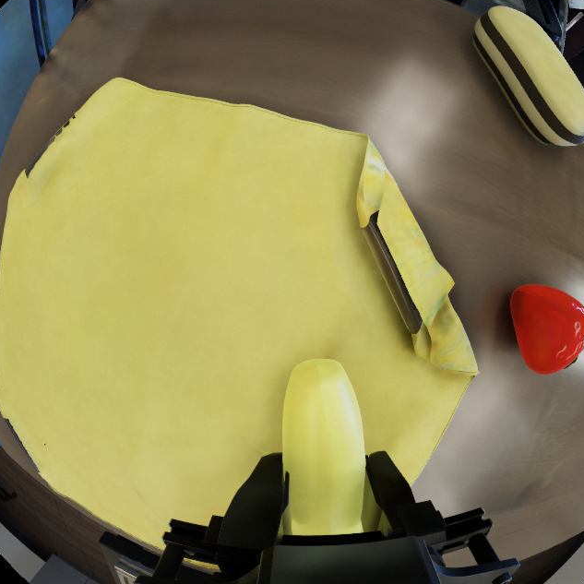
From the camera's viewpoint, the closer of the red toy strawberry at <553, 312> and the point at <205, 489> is the red toy strawberry at <553, 312>.
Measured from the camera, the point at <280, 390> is 11.9cm away.
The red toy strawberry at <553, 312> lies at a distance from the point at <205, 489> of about 19.3cm.
